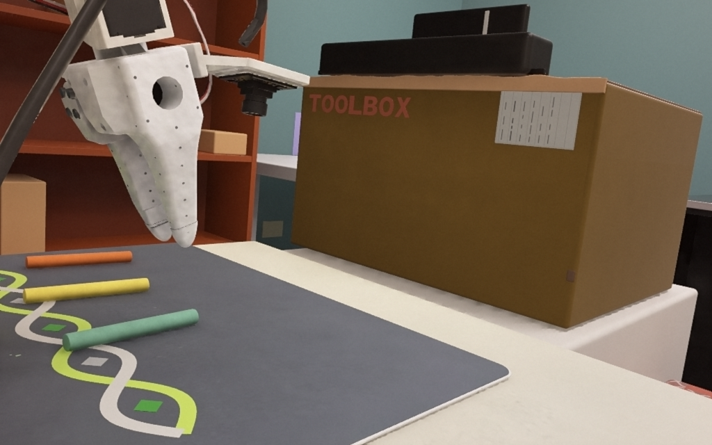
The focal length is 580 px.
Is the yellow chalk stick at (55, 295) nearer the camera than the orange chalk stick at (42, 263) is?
Yep.

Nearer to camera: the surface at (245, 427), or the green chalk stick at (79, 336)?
The surface at (245, 427).

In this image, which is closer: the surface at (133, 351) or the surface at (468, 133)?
The surface at (133, 351).

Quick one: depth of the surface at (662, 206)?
65.2 cm.

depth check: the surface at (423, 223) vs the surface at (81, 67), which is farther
The surface at (423, 223).

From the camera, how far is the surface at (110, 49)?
26.9 cm.

